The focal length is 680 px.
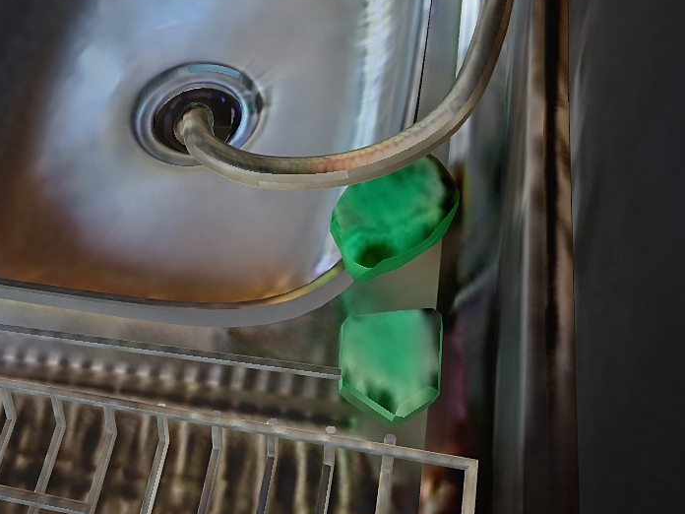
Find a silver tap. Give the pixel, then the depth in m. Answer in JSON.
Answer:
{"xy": [441, 124], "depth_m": 0.337}

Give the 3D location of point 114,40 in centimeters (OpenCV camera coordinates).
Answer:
(-21.6, -20.5, 62.8)

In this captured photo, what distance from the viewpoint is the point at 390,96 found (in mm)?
549

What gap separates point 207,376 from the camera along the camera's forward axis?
1.180 ft

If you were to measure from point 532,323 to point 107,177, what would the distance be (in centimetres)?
39.8

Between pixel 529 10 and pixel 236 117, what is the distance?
296mm

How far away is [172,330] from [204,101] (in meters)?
0.304

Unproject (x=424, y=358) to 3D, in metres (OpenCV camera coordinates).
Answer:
(0.039, 0.049, 0.330)

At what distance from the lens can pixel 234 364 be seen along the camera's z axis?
0.342 m

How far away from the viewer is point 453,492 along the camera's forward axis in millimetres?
321

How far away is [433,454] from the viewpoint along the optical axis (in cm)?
30.3

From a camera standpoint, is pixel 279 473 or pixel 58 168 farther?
pixel 58 168

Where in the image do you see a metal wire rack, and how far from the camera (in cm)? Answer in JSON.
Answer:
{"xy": [386, 450], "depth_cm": 30.4}

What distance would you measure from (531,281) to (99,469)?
217 mm

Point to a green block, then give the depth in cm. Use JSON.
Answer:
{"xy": [380, 371], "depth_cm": 32.8}

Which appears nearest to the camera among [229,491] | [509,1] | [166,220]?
[229,491]

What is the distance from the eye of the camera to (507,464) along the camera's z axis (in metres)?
0.289

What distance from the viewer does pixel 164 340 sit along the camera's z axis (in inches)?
14.51

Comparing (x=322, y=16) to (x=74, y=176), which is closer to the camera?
(x=74, y=176)

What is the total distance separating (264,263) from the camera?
0.520 m
